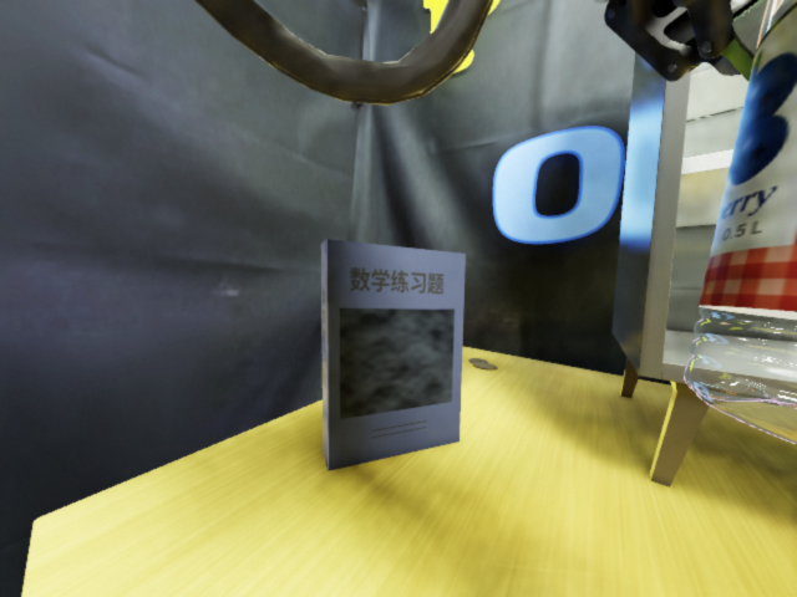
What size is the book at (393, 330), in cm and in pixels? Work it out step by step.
Physical size ≈ 24.6 cm
Opposite edges: (393, 246), (393, 456)
Size in the image = 456 - 246 = 210 px
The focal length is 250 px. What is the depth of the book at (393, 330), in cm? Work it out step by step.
Depth = focal length * physical size / size in the image = 250 * 24.6 / 210 = 29.3 cm
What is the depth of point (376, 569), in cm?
17.9
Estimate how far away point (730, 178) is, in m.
0.087
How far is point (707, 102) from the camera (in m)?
0.408
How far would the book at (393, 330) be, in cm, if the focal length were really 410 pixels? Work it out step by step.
Depth = focal length * physical size / size in the image = 410 * 24.6 / 210 = 48.0 cm
